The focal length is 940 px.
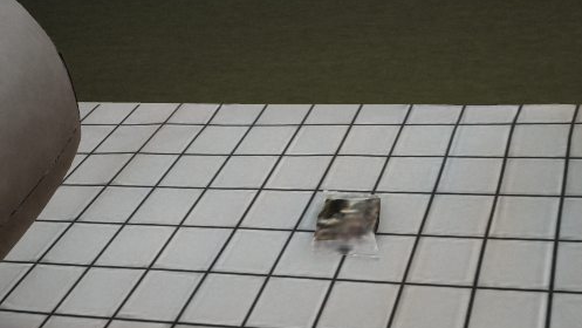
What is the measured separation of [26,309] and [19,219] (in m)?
0.247

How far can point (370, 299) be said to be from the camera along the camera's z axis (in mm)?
494

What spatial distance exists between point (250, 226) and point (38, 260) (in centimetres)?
13.2

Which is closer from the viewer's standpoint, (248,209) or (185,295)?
(185,295)

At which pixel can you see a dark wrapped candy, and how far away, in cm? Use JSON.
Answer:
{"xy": [337, 230], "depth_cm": 54.8}

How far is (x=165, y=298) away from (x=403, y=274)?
13.2 cm

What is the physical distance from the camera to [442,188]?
587mm

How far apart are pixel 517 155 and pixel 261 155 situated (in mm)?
175

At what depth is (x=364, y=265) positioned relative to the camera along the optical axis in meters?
0.523

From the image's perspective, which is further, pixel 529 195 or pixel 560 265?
pixel 529 195

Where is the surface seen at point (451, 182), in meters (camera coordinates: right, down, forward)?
(0.101, 0.011, 0.592)

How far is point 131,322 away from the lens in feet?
1.657

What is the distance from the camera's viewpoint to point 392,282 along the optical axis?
0.504 meters

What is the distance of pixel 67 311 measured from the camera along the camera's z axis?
0.524 m

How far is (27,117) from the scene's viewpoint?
11.64 inches

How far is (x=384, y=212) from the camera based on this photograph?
1.872 feet

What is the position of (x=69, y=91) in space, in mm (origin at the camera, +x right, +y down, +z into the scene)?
(-74, -24, 316)

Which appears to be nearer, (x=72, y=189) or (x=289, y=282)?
(x=289, y=282)
